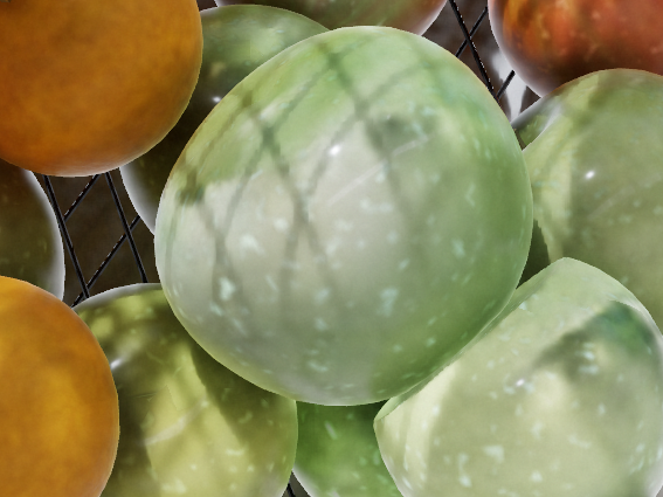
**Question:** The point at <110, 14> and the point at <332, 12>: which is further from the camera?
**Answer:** Given the point at <110, 14> and the point at <332, 12>, the farther one from the lens is the point at <332, 12>.

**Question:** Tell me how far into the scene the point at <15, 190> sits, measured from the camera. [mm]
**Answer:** The point at <15, 190> sits 338mm from the camera.

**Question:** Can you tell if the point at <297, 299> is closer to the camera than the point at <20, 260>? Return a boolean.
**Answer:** True

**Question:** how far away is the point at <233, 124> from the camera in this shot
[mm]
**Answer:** The point at <233, 124> has a depth from the camera of 303mm.

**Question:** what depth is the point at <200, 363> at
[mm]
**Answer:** Measured from the camera, the point at <200, 363> is 326mm away.

